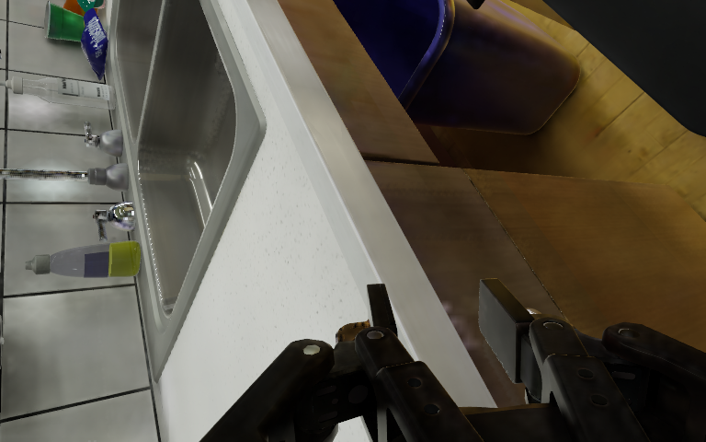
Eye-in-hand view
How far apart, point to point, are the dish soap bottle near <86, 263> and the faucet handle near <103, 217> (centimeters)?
roughly 10.1 cm
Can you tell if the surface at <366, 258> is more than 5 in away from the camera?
yes
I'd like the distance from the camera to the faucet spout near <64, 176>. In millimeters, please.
roughly 818 mm
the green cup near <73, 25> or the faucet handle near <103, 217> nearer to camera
the faucet handle
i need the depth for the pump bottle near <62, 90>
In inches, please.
roughly 36.4 in
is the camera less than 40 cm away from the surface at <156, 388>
no
